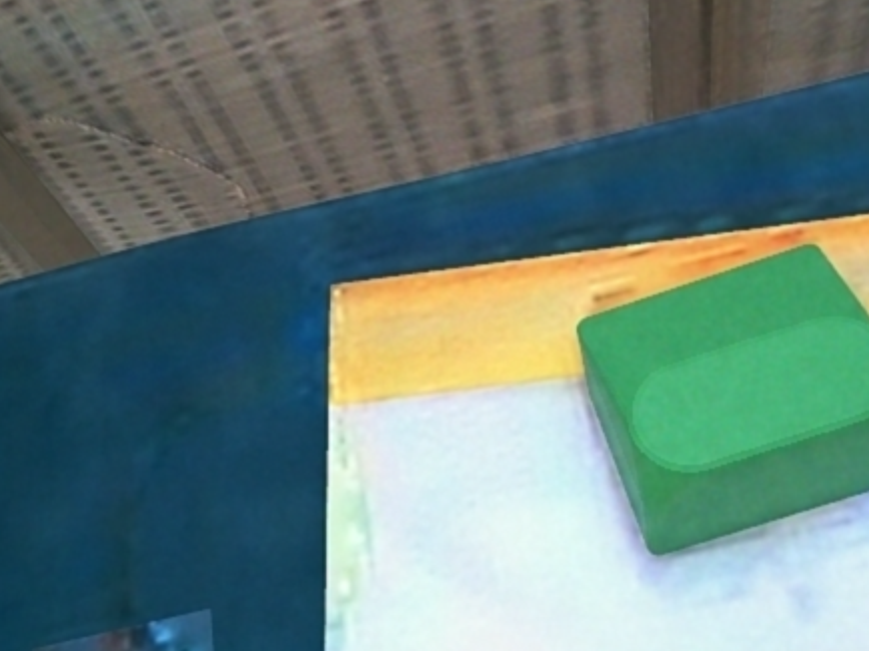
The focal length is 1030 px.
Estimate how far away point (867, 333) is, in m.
0.226
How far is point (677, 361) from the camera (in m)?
0.230
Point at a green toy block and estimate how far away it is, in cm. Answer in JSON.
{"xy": [737, 433], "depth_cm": 22.0}
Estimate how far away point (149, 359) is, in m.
0.328
